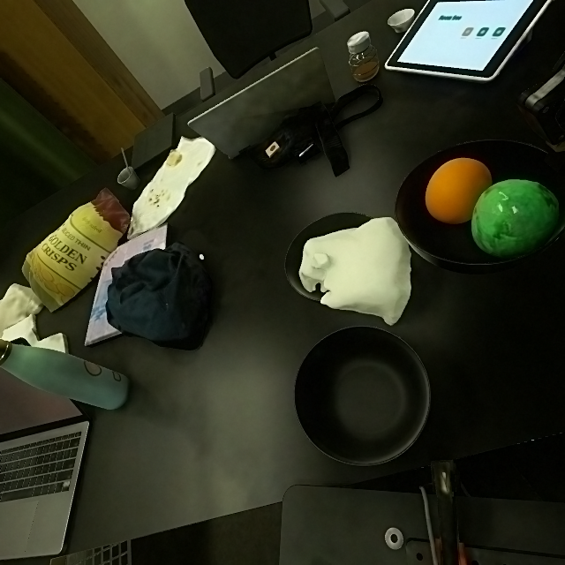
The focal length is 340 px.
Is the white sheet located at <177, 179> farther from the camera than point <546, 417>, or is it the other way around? the white sheet located at <177, 179>
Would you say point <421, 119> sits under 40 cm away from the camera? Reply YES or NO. NO
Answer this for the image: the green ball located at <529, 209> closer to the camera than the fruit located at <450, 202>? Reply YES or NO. YES
